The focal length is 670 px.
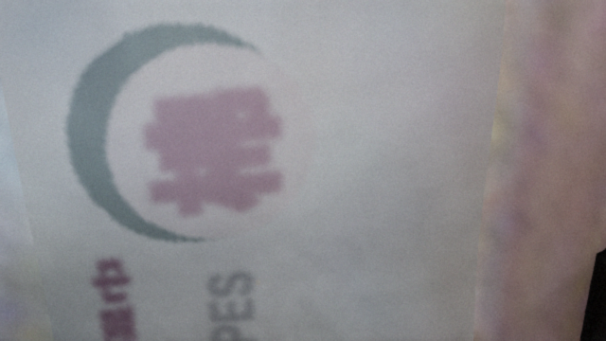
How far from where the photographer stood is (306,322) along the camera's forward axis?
0.251ft

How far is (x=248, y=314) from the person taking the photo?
7.7 cm

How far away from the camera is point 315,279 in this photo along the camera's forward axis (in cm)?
7.3

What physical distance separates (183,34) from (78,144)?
1.5cm

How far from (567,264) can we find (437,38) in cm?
3.1

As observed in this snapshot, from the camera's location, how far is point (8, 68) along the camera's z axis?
0.205ft

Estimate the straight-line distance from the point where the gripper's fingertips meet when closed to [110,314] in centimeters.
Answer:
2.1

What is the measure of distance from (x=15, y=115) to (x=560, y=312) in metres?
0.06

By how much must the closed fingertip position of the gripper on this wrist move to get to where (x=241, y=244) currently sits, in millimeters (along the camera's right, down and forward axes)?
(0, -8, -18)

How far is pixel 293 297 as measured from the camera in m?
0.07

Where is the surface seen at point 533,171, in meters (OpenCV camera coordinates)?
(0.024, 0.000, 0.069)

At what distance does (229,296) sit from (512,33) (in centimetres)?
4.1

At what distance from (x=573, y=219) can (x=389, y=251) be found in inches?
0.80

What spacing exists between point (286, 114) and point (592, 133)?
3.1cm

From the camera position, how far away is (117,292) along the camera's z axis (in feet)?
0.24

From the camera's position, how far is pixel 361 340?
7.6cm

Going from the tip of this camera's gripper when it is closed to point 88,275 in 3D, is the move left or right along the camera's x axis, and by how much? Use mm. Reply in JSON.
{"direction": "left", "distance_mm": 17}

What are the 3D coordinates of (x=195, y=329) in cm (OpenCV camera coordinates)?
(-1.3, 1.9, 7.9)

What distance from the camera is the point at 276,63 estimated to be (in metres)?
0.06

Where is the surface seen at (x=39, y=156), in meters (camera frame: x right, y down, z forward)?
(-0.026, -0.001, 0.066)

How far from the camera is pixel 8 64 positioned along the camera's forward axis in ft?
0.20
